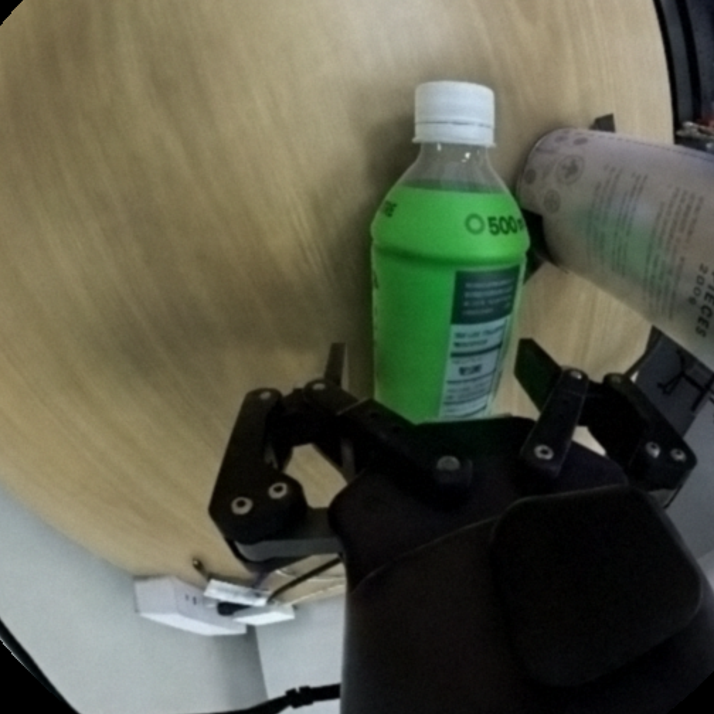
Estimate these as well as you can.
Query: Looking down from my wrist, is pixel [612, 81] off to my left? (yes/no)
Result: No
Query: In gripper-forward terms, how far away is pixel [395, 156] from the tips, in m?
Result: 0.006
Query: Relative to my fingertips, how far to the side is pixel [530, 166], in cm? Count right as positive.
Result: 5.4
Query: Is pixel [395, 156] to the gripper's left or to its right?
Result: left
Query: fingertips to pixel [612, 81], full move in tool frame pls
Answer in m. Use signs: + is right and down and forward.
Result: (0.131, -0.176, 0.036)
